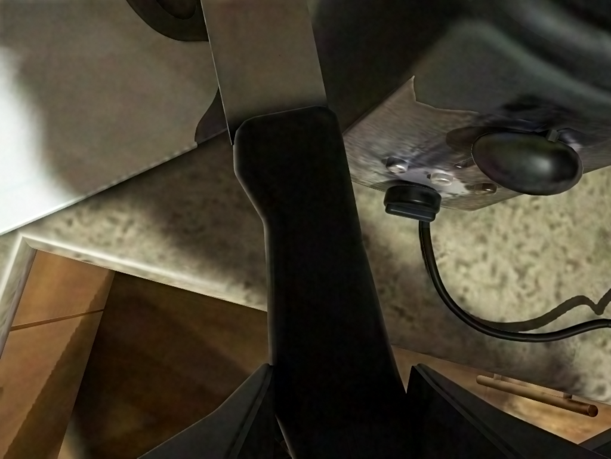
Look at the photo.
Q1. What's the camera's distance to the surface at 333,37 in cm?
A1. around 22.3 cm

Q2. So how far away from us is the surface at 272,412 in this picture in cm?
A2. around 12.1 cm

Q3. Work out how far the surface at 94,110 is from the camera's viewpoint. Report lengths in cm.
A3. around 29.9 cm

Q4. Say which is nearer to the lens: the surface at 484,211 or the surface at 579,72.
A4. the surface at 579,72

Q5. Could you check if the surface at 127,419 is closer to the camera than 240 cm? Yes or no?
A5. yes

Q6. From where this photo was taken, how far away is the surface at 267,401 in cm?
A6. around 10.5 cm

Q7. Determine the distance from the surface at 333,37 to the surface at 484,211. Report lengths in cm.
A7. around 17.2 cm

